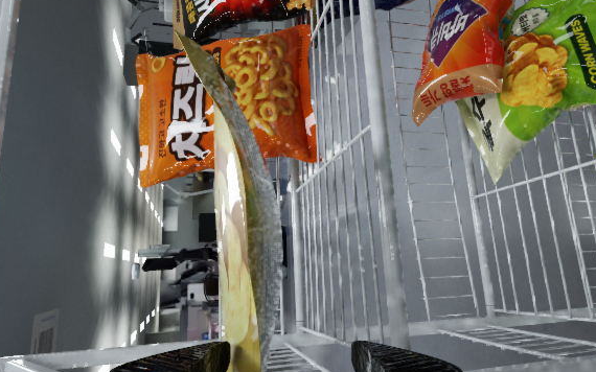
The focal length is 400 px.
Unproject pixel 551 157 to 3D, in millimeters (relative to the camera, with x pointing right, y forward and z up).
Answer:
(751, 1181, 86)

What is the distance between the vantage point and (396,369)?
0.124m

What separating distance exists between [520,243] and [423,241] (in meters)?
0.559

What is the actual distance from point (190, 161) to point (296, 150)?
12.4cm

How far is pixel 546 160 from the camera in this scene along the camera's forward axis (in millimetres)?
1199

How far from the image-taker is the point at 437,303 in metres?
1.726

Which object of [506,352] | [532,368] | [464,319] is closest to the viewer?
[532,368]

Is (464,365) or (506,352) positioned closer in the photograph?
(506,352)

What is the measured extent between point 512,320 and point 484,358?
1.058 m

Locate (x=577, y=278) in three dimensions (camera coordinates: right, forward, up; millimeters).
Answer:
(767, 1100, -254)

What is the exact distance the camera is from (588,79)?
375 mm

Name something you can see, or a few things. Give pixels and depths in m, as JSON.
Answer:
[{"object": "green corn snack bag", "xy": [546, 48], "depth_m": 0.410}]

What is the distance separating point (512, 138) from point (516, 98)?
0.149 feet

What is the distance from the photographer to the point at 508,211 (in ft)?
4.403

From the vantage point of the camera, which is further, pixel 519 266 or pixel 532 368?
pixel 519 266

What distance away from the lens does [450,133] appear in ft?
5.418

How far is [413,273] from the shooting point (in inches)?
75.34

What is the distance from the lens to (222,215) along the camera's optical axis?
0.192m
